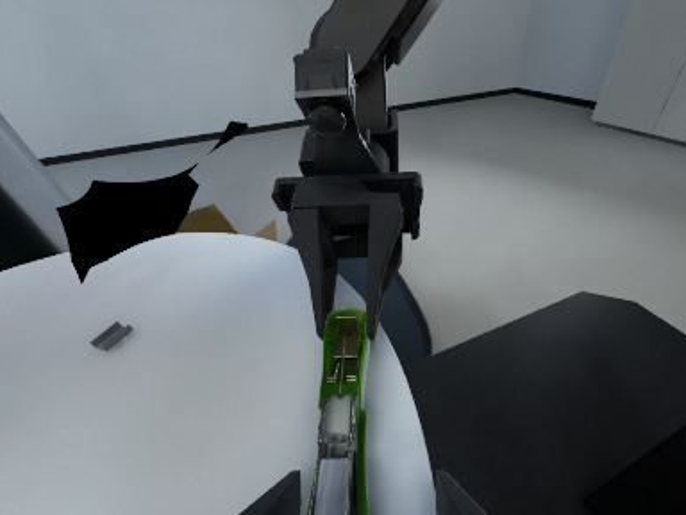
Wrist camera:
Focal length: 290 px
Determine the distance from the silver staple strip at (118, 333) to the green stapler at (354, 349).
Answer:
about 17.2 centimetres
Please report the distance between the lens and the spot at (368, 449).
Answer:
about 14.3 centimetres
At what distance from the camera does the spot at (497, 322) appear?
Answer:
about 78.2 centimetres
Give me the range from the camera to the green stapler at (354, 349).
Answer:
about 17.2 centimetres
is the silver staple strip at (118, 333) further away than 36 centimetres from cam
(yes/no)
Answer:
no
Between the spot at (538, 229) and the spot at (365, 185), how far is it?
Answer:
about 119.3 centimetres
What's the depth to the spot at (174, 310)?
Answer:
about 24.9 centimetres
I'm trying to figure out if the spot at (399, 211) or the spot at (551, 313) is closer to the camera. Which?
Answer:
the spot at (399, 211)
